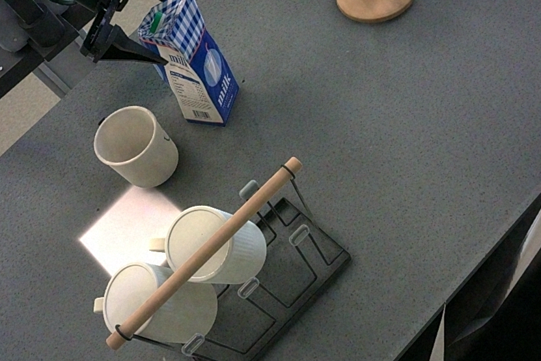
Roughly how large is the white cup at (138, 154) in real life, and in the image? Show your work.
True size: about 12.1 cm
Edge pixels: (110, 114), (160, 184)
Apparent size = sqrt((160 - 110)^2 + (184 - 114)^2) = 86 px
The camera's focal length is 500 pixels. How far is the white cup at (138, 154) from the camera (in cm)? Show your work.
Distance from the camera = focal length * true size / apparent size = 500 * 12.1 / 86 = 70.3 cm
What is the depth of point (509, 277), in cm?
64.7
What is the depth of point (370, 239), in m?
0.637
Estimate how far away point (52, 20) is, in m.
0.892
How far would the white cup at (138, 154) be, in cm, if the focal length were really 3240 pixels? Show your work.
Distance from the camera = focal length * true size / apparent size = 3240 * 12.1 / 86 = 455.9 cm
